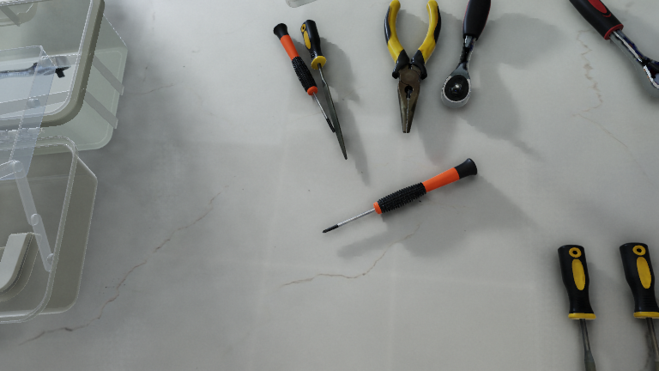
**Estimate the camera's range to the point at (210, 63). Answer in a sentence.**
Relative to the camera, the point at (210, 63) sits at a depth of 470 mm.

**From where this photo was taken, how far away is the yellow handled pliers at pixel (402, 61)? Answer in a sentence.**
The yellow handled pliers at pixel (402, 61) lie at roughly 423 mm from the camera.

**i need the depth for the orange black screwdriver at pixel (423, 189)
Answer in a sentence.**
In this image, the depth of the orange black screwdriver at pixel (423, 189) is roughly 369 mm.

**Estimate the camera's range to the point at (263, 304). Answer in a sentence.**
The point at (263, 304) has a depth from the camera of 357 mm.

